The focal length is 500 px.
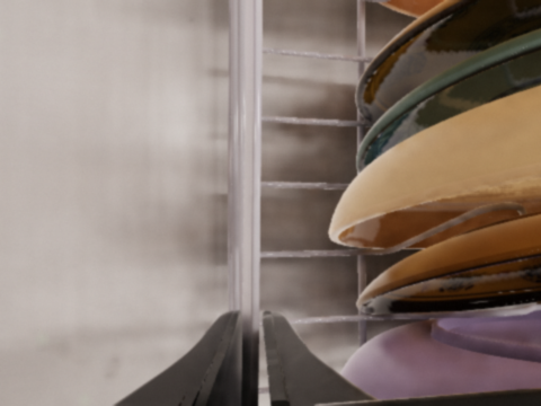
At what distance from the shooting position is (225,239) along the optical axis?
0.783ft

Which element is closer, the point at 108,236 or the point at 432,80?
the point at 432,80

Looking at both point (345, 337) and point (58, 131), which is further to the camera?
point (345, 337)

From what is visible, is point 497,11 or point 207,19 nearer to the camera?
point 497,11

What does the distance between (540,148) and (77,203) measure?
184 mm

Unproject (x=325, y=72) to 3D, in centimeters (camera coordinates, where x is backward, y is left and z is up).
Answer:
(-25.5, -2.8, 6.7)

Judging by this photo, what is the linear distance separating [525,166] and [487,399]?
0.077 m

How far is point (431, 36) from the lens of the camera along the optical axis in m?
0.189

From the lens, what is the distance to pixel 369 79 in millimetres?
188

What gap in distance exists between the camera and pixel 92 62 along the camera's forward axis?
0.221 meters

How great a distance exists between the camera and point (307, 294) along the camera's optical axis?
25.1cm

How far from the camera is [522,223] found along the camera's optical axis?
0.489 ft

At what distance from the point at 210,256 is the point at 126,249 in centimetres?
3.9

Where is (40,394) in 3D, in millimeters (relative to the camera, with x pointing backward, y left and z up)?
(-213, 100, -83)

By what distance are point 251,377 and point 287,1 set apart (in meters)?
0.193

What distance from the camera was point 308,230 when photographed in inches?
9.90

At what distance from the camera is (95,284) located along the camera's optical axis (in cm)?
22.1
